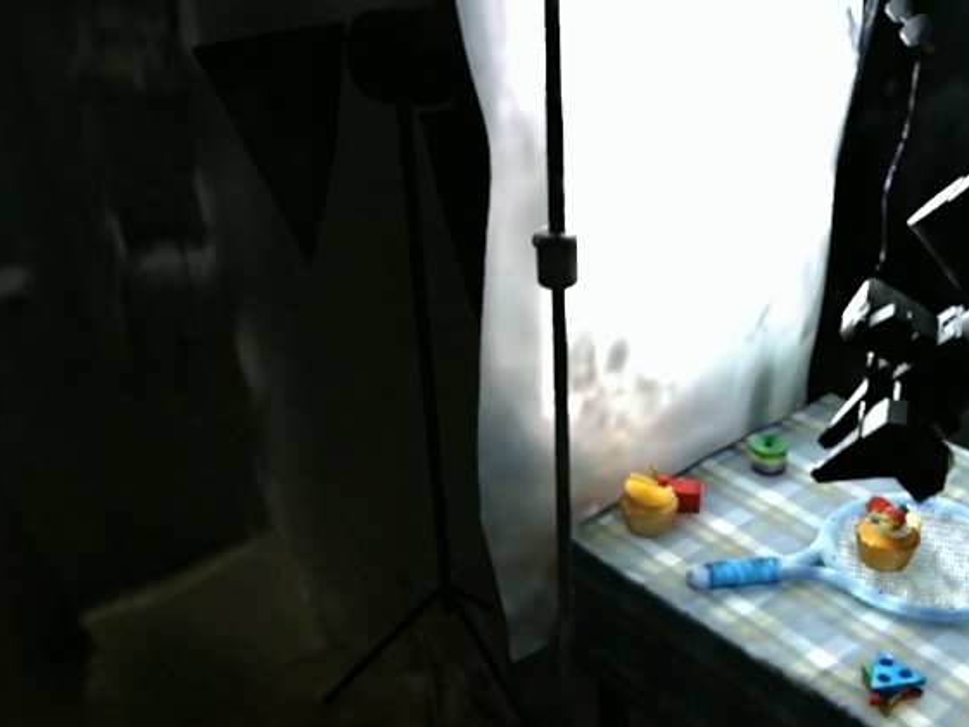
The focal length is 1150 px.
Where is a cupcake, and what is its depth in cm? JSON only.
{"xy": [878, 532], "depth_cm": 122.1}
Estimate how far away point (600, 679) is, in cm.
135.5
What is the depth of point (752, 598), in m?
1.21
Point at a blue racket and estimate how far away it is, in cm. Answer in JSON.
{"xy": [798, 568], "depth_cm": 122.6}
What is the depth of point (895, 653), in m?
1.14
